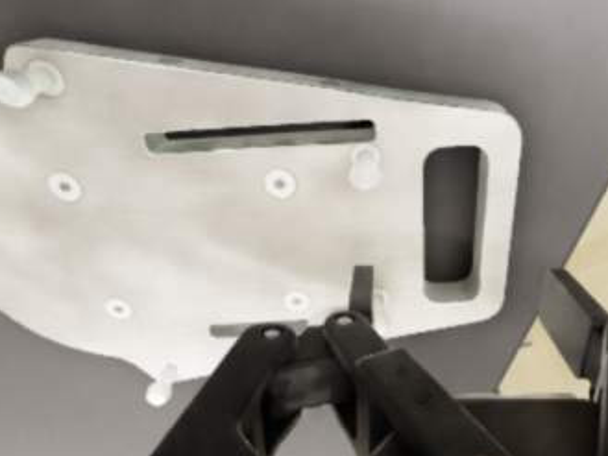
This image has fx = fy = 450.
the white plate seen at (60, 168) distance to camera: 22.8 cm
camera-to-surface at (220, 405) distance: 9.1 cm
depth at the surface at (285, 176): 21.3 cm
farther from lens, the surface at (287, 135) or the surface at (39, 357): The surface at (39, 357)
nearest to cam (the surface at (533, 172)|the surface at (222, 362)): The surface at (222, 362)
